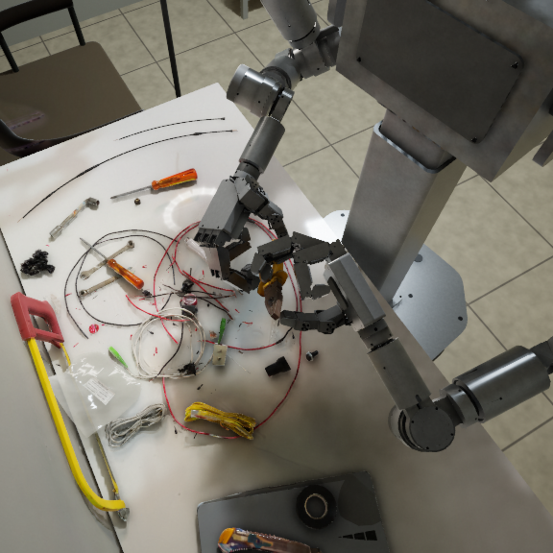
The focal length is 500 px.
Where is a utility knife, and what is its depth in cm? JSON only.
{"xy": [228, 539], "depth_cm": 81.2}
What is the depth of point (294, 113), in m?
2.327
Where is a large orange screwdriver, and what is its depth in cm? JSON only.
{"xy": [189, 175], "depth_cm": 118.6}
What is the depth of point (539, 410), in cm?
165.3
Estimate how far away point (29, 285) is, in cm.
108.3
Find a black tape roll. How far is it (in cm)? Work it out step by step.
Pixel: (302, 501)
Opposite edges: (301, 522), (331, 492)
Size in the image = √((331 − 301)² + (522 − 492)²) = 42 px
Real size ≈ 6.8 cm
Depth = focal length × real size ÷ size in the image = 500 × 6.8 ÷ 42 = 81.0 cm
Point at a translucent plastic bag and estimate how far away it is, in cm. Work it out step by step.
Pixel: (108, 390)
Opposite edges: (65, 411), (120, 368)
Size in the image = √((120 − 65)² + (411 − 368)²) = 70 px
Real size ≈ 13.1 cm
Depth = focal length × real size ÷ size in the image = 500 × 13.1 ÷ 70 = 93.6 cm
